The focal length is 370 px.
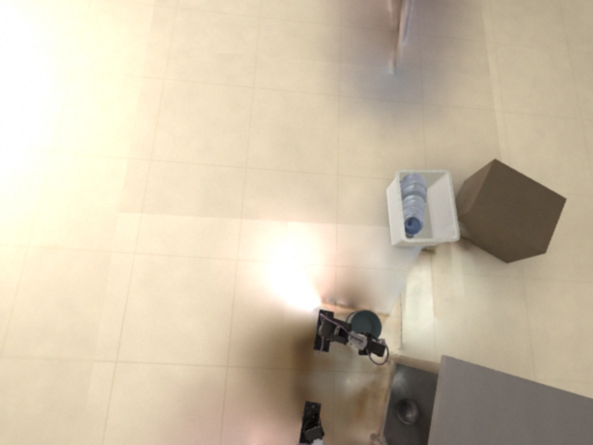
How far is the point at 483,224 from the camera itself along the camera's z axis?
84.22 inches

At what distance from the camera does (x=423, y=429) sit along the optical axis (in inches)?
74.66

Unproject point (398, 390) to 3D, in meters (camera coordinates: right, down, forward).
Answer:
(0.534, 0.877, 1.937)

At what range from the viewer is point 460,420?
1.352m

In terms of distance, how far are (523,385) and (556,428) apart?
0.181 metres

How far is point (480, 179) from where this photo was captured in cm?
222.1

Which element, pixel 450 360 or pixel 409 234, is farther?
pixel 409 234

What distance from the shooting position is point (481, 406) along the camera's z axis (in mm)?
1372

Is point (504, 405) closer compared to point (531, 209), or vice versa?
point (504, 405)

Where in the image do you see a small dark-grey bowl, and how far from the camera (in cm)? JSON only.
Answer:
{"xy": [410, 415], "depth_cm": 190.4}

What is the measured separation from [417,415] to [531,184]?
1.450 metres

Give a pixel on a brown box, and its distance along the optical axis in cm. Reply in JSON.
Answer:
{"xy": [496, 200], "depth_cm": 211.6}

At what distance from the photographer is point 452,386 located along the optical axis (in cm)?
138.2

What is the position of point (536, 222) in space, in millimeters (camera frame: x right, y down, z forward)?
(1360, 3, 2102)

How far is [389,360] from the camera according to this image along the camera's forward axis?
2085 millimetres

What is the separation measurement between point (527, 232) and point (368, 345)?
114.5 cm

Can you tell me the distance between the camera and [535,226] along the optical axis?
209.4 cm

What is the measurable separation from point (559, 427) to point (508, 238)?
103.3cm

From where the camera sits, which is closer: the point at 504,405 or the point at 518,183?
the point at 504,405
